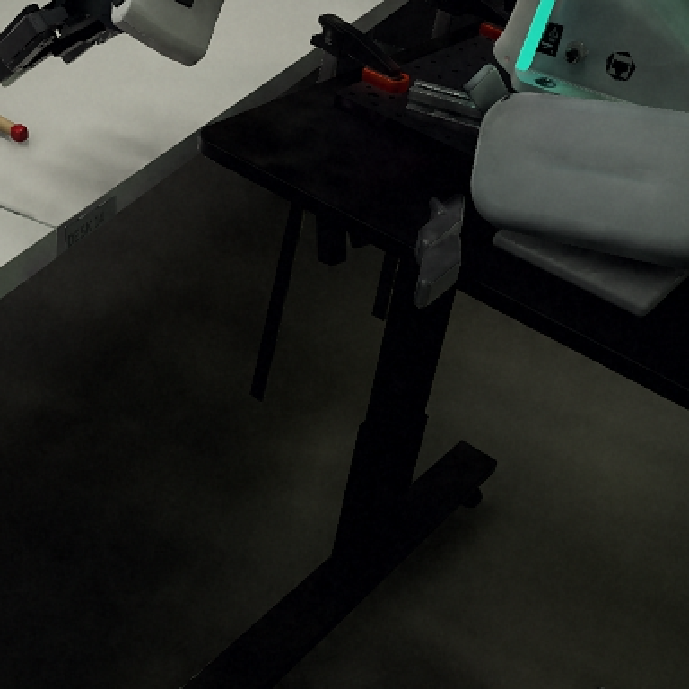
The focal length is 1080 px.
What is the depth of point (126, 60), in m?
1.061
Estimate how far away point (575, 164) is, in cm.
73.5
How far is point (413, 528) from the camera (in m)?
1.498
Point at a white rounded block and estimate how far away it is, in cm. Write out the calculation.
Position in the image: (594, 173)
Edges: (571, 283), (613, 102)
Span in pixels = sqrt((613 - 571)**2 + (283 - 102)**2) = 186 px
Physical span ~ 12.5 cm
Distance from the camera = focal length * physical span / span in pixels = 1080 * 12.5 / 186 = 72.6 cm
